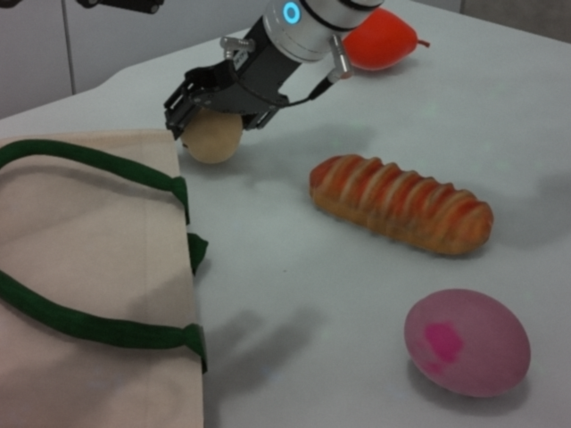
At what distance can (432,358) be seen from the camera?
0.448m

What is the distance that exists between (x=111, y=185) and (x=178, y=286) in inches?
5.03

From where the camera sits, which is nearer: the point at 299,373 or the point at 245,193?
the point at 299,373

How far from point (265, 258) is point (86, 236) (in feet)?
0.446

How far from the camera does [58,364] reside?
40.7cm

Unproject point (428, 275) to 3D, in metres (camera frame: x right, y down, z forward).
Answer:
(0.099, 0.043, 0.574)

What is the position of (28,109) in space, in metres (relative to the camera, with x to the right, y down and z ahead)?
(-0.255, -0.104, 0.822)

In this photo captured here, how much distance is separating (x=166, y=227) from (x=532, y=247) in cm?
26.9

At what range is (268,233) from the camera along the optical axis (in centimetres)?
61.6

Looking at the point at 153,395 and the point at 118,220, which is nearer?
the point at 153,395

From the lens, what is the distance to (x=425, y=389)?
18.83 inches

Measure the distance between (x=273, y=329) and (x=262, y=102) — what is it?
0.216 metres

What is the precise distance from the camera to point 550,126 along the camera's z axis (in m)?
0.785

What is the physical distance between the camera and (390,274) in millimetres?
574

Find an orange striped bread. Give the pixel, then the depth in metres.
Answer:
(456,217), 0.584 metres

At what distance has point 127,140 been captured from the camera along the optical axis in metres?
0.621

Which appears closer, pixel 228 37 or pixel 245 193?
pixel 228 37

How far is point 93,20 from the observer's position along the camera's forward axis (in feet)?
2.756
